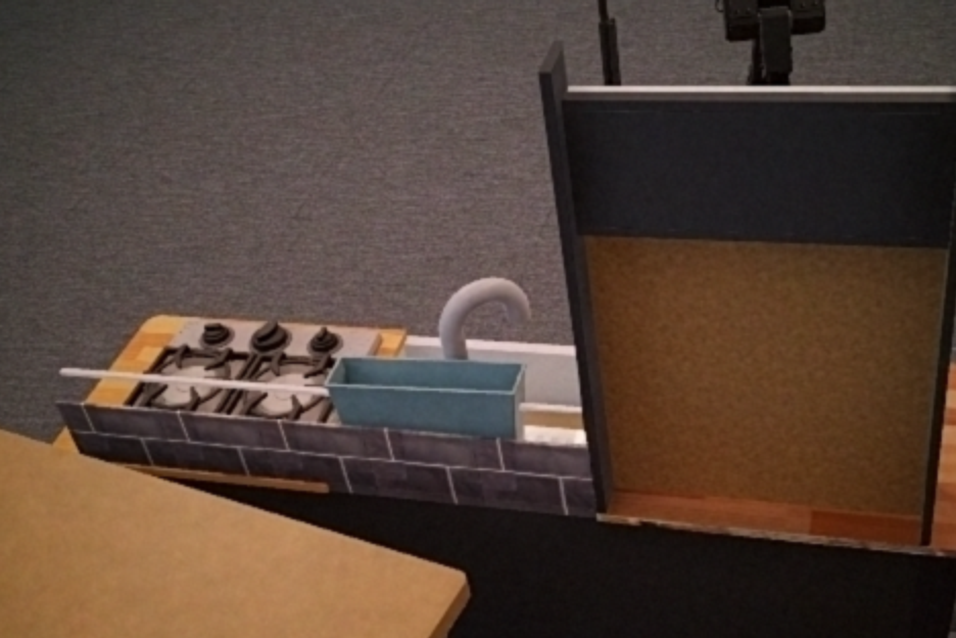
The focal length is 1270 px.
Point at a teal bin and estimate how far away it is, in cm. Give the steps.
Location: (391, 389)
Edge pixels: (327, 388), (524, 401)
Size in pixels = √((524 - 327)² + (401 - 388)²) = 197 px
Real size ≈ 21.5 cm
Distance from the camera = focal length × real size / size in pixels = 1270 × 21.5 / 197 = 138.6 cm
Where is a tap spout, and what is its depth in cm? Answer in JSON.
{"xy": [462, 309], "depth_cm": 133.3}
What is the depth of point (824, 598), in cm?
137.2
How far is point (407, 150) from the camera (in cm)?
311.5
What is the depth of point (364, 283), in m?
2.698
